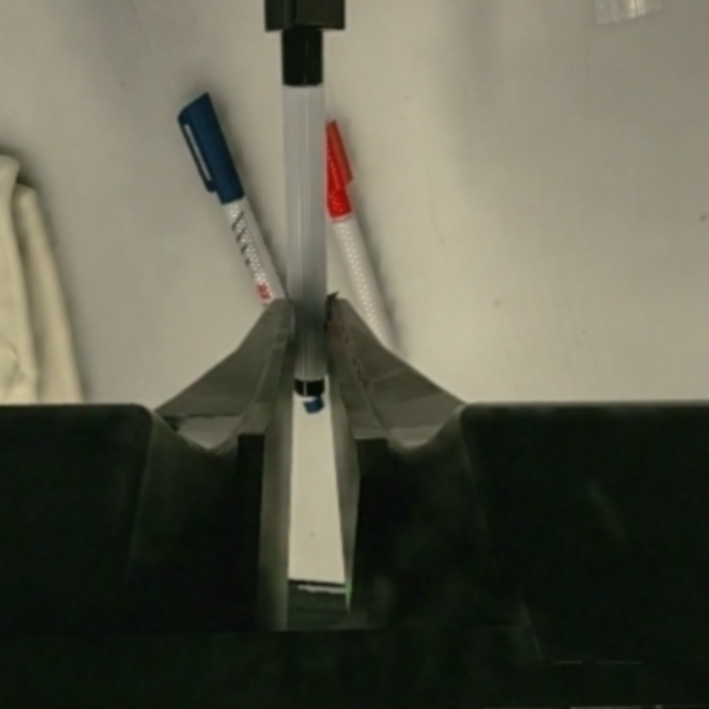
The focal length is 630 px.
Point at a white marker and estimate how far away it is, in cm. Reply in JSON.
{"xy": [306, 261], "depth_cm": 13.9}
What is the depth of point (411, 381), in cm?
9.1
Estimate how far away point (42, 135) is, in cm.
28.0
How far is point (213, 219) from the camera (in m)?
0.265
